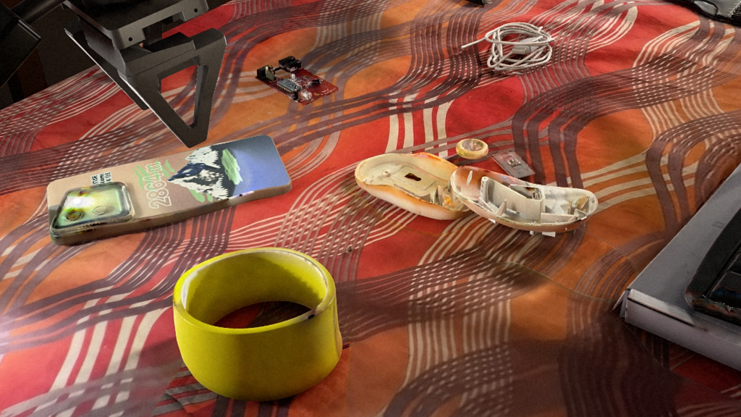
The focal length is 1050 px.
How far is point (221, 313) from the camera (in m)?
0.653
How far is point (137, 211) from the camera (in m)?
0.742
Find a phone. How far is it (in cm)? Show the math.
Location: (229, 185)
Edges: (48, 215), (283, 163)
Span in the image = √((283 − 48)² + (215 − 163)²) = 241 px
Physical span ≈ 17.1 cm
Distance = focal length × physical span / span in the image = 1050 × 17.1 / 241 = 74.5 cm
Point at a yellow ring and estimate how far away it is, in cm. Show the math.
Location: (233, 368)
Edges: (176, 335), (337, 314)
Span in the image = √((337 − 176)² + (335 − 314)²) = 162 px
Physical span ≈ 9.1 cm
Distance = focal length × physical span / span in the image = 1050 × 9.1 / 162 = 59.0 cm
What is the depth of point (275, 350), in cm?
57.2
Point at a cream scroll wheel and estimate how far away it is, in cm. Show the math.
Location: (475, 146)
Edges: (455, 149), (488, 149)
Span in the image = 488 − 455 = 33 px
Physical span ≈ 2.4 cm
Distance = focal length × physical span / span in the image = 1050 × 2.4 / 33 = 76.4 cm
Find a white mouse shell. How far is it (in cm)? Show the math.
Location: (558, 211)
Edges: (453, 190), (589, 218)
Span in the image = √((589 − 453)² + (218 − 190)²) = 139 px
Physical span ≈ 9.3 cm
Distance = focal length × physical span / span in the image = 1050 × 9.3 / 139 = 70.3 cm
